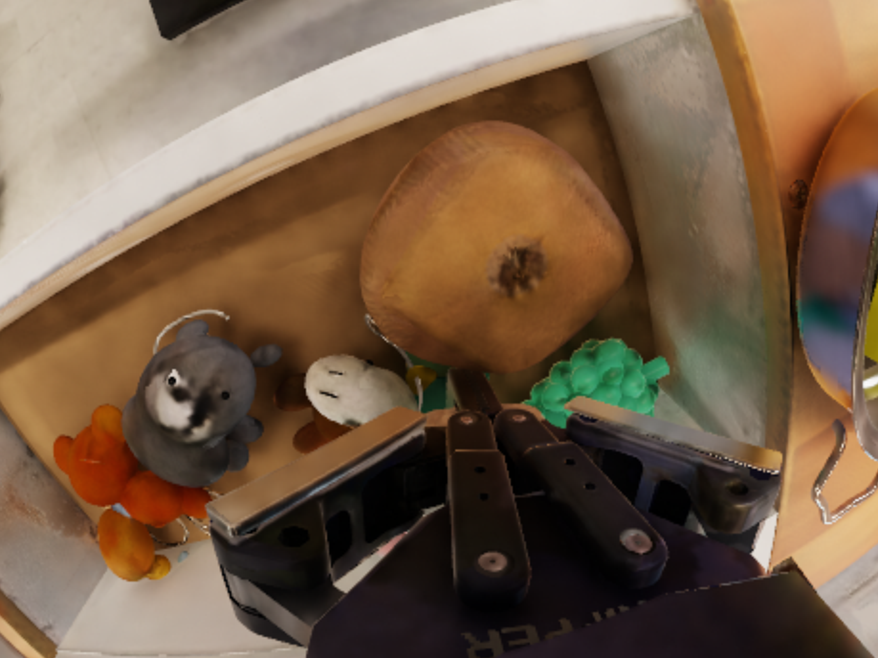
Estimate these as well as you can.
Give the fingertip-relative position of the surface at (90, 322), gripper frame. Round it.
6 in to the left, 1 in up and 1 in forward to get there.
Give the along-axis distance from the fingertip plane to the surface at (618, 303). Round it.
1 in along the approach axis.
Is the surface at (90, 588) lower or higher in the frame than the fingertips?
In the frame, the surface at (90, 588) appears lower than the fingertips.
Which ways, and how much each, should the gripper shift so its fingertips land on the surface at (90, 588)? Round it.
8 in to the left, 5 in down and 0 in forward to get there.
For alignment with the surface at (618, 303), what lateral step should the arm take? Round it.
Roughly 3 in to the right for the surface at (618, 303).
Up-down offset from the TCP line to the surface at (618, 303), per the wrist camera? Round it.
Approximately 1 in up.
